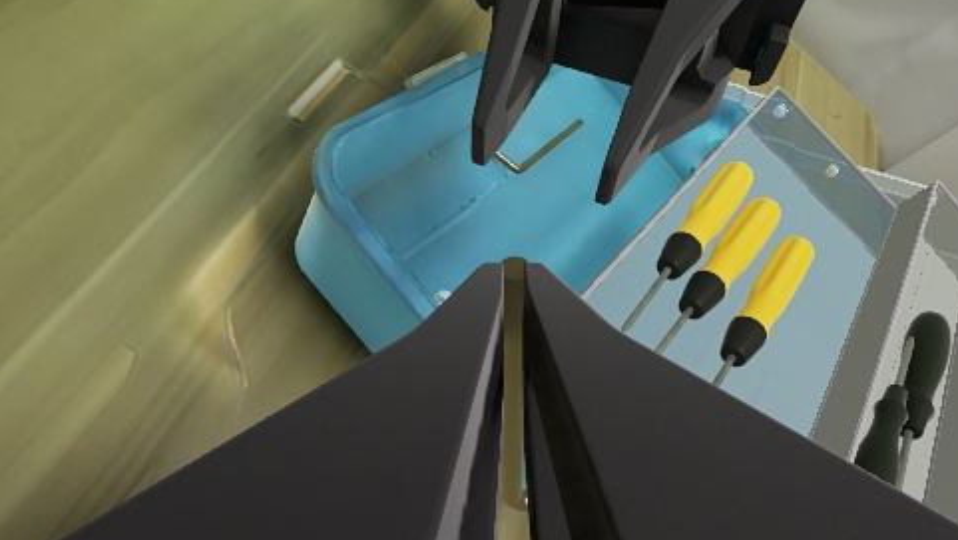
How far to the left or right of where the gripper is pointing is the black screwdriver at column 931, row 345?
180 millimetres to the right
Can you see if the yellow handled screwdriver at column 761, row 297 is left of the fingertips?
No
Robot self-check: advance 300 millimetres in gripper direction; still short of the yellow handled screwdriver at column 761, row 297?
No
